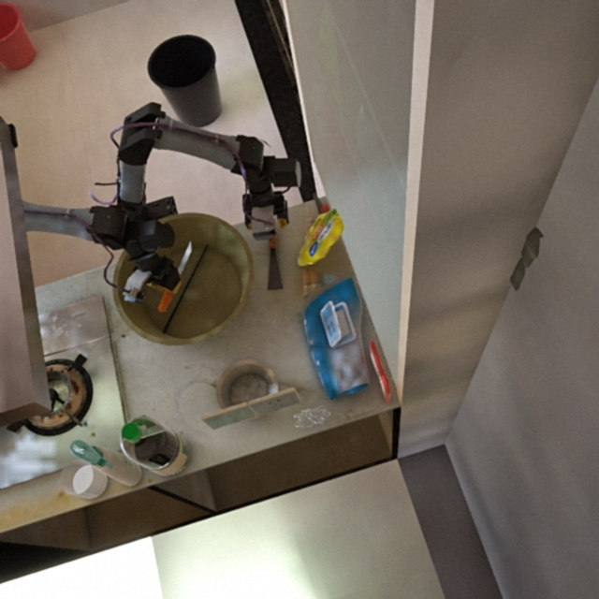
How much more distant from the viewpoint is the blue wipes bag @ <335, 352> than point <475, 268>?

2.2 feet

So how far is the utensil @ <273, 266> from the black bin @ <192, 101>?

4.0 feet

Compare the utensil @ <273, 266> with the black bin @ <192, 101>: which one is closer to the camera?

the utensil

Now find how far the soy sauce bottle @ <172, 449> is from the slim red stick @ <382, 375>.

1.6 feet

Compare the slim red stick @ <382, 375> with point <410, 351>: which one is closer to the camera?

point <410, 351>

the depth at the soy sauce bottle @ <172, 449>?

4.8 feet

